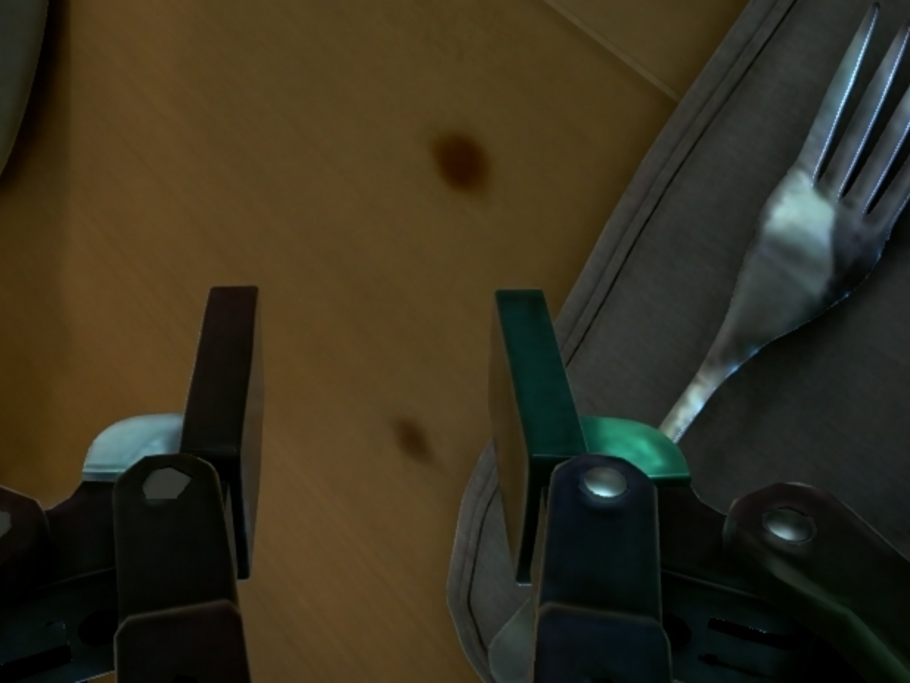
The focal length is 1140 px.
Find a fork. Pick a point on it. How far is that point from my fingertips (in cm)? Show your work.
Where the fingertips would meet: pixel (378, 340), depth ≈ 16.9 cm
Fork: pixel (786, 250), depth ≈ 20.7 cm
Ahead = object depth - fingertip depth = 20.7 - 16.9 = 3.8 cm
Right of the fingertips ≈ 7.5 cm
Down from the fingertips ≈ -1.4 cm
Straight-line distance = √(ahead² + right² + down²) = √(3.8² + 7.5² + (-1.4)²) = 8.5 cm
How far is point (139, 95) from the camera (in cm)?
35.6
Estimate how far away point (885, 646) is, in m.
0.106
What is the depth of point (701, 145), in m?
0.219
